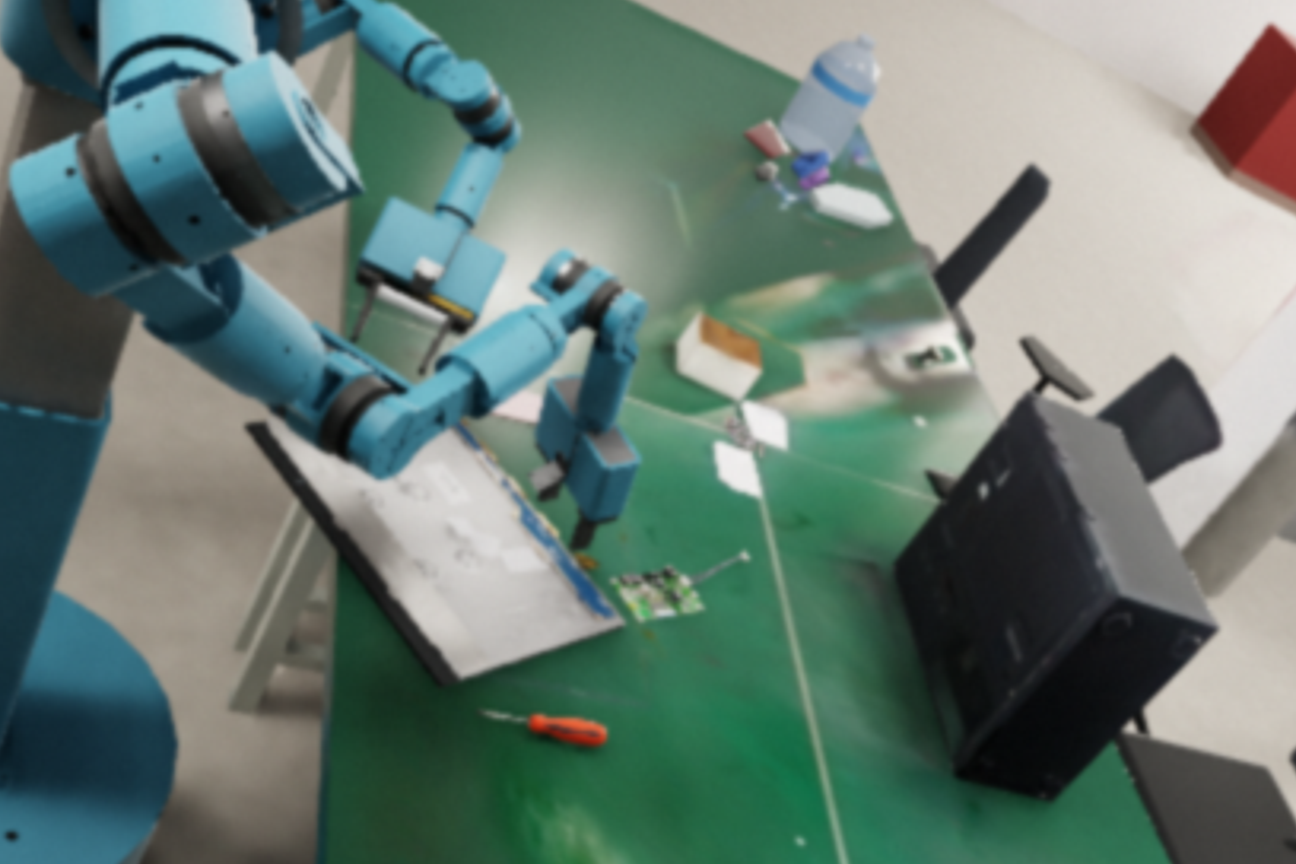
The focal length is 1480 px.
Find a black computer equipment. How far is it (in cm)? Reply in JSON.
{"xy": [1018, 684], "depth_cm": 188.4}
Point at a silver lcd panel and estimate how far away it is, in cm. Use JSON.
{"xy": [420, 557], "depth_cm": 169.2}
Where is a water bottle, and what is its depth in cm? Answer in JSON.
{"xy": [843, 103], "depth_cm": 321.2}
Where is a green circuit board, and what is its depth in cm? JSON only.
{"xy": [652, 595], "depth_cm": 187.9}
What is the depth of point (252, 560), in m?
2.59
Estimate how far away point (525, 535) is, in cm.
181.9
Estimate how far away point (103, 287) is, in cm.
94.9
